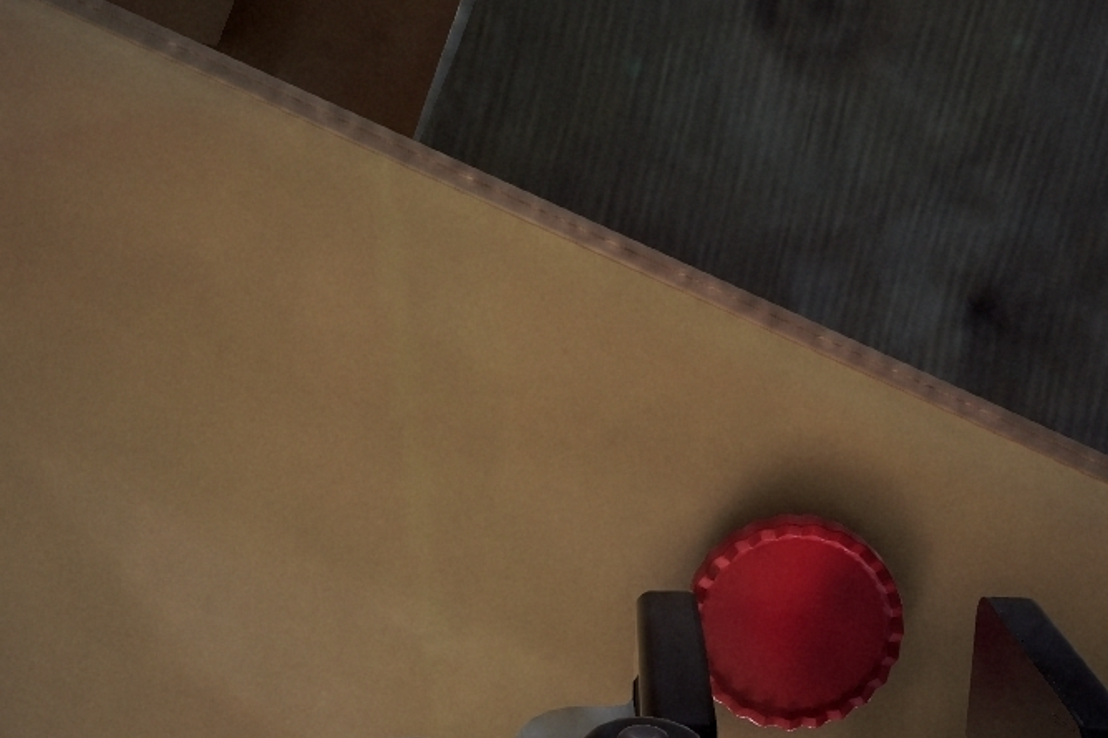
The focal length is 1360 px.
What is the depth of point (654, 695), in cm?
13.5
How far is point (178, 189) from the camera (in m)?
0.19
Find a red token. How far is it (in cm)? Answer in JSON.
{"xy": [768, 587], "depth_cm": 20.2}
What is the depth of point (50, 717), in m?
0.21
